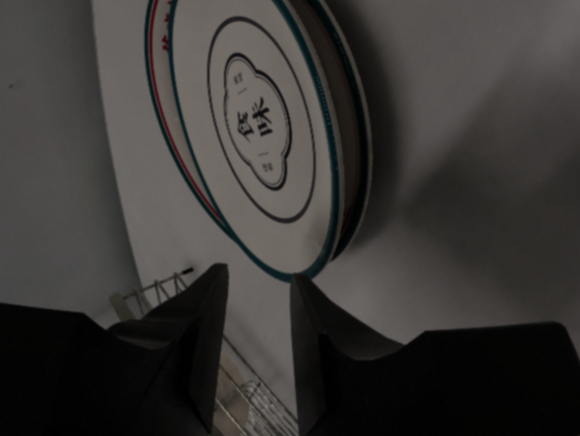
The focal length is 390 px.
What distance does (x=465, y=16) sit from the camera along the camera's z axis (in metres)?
0.114

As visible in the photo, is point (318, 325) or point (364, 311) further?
point (364, 311)

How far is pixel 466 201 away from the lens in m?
0.151

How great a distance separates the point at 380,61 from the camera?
15.1 cm

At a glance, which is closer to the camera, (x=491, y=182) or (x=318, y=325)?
(x=318, y=325)

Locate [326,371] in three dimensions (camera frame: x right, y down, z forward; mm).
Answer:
(8, 33, 79)

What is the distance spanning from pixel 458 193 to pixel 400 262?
0.191 feet

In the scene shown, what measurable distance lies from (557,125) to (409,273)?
111 millimetres

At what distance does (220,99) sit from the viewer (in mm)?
235

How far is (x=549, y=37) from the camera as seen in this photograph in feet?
0.313

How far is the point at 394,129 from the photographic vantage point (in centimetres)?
16.3

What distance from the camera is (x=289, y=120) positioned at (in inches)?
6.94

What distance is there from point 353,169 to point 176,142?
0.180 m

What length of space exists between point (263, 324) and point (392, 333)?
7.48 inches

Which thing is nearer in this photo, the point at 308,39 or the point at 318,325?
the point at 318,325

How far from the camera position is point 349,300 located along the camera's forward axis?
252 millimetres

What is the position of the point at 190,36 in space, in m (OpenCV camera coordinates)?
(-0.062, -0.114, 0.221)
